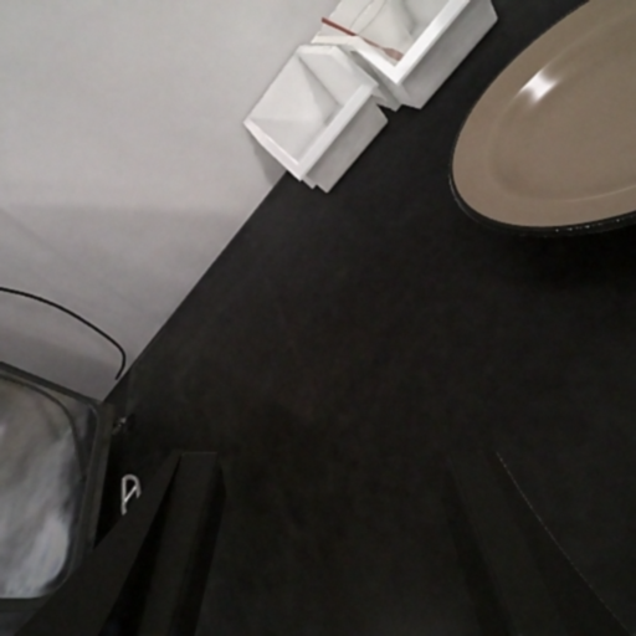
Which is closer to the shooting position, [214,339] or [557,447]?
[557,447]

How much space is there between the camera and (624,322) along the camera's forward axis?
0.791 ft

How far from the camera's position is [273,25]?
63.2 centimetres

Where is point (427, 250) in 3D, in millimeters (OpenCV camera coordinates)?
(110, -68, 390)

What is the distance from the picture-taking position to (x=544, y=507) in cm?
22.7

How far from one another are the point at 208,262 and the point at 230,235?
7.7cm

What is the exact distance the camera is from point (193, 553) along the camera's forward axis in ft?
0.283

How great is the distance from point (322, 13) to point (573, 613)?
799 millimetres

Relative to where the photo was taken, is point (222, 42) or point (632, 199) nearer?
point (632, 199)

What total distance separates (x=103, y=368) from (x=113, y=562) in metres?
0.934

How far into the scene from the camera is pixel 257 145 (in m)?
0.726

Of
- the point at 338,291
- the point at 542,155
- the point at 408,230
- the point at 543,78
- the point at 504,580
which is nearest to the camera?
the point at 504,580

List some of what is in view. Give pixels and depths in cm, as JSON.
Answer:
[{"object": "empty white bin", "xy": [317, 96], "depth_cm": 70.3}]

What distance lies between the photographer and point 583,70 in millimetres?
313

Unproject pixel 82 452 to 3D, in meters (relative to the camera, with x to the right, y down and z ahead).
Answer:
(-0.377, 0.216, 0.622)

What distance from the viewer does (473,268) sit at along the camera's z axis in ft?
1.115

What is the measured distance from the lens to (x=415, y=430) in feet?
1.014

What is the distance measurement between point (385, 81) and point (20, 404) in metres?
0.724
